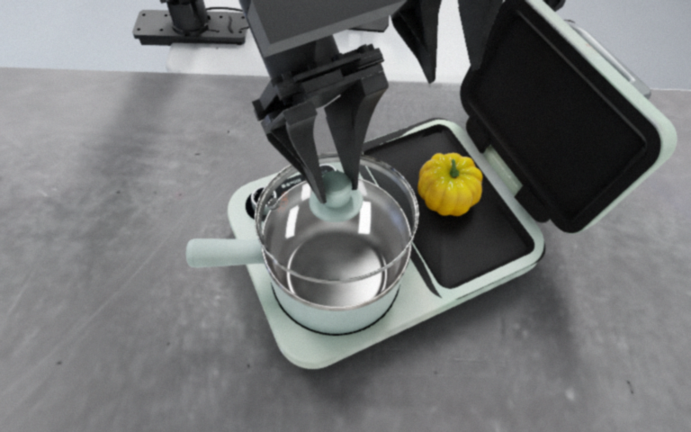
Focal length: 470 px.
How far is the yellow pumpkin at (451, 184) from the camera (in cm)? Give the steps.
True span ≈ 7.7 cm
Endpoints: (418, 184), (481, 184)
Span in pixels = 481 - 418 = 63 px
Depth = focal length × true span / span in pixels = 470 × 7.7 / 63 = 57.4 cm
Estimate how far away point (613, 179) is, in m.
0.488
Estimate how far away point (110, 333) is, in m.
0.572
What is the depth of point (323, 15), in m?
0.263
